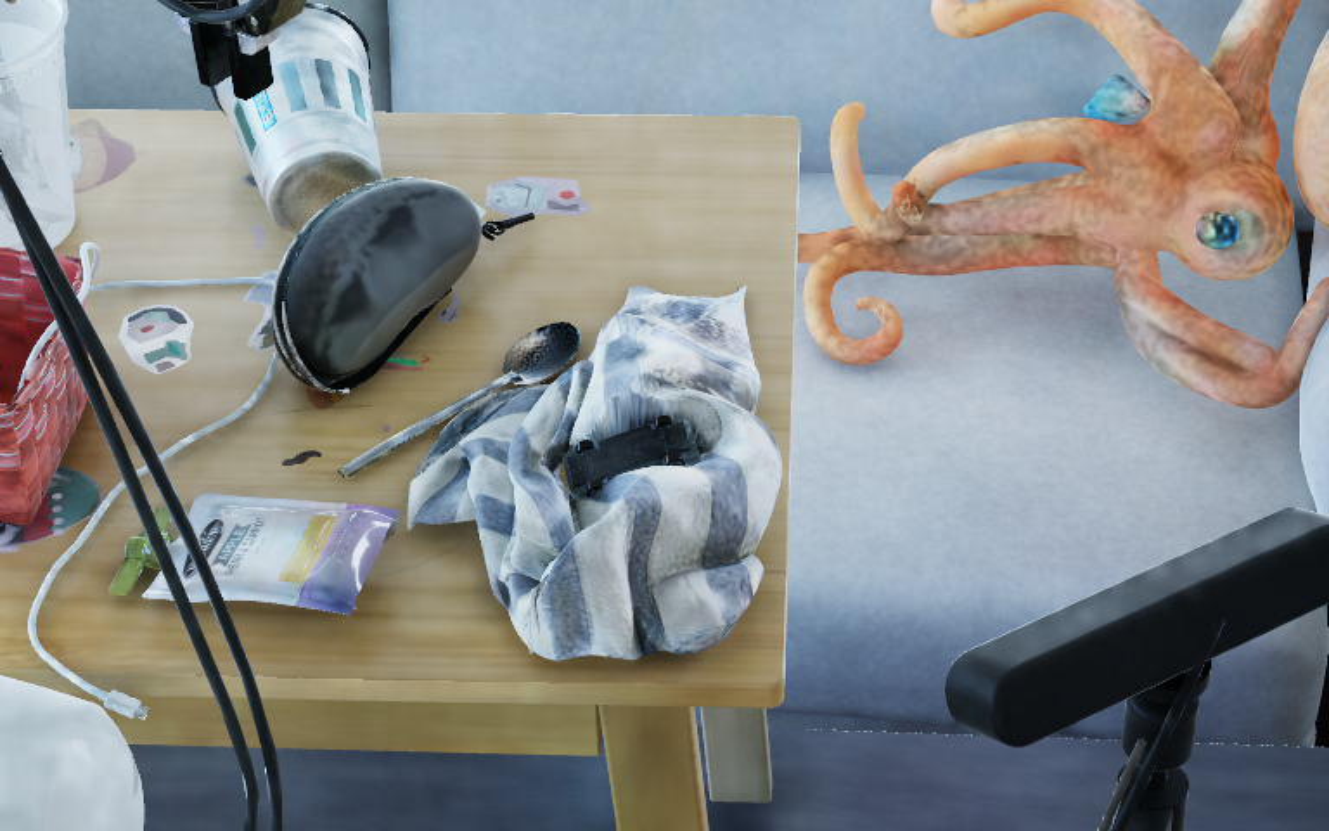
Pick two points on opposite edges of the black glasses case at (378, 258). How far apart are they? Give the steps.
Actual span ≈ 8.3 cm
Edge pixels: (327, 205), (429, 311)
Span in the image = √((429 - 327)² + (311 - 205)²) = 147 px
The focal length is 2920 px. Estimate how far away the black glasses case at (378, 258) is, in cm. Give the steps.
Depth = focal length × actual span / span in the image = 2920 × 8.3 / 147 = 164.9 cm
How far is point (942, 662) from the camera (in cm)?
225.4
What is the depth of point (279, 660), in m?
1.401
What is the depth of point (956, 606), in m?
2.234
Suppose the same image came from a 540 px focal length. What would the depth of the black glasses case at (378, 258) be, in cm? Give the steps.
Depth = focal length × actual span / span in the image = 540 × 8.3 / 147 = 30.5 cm
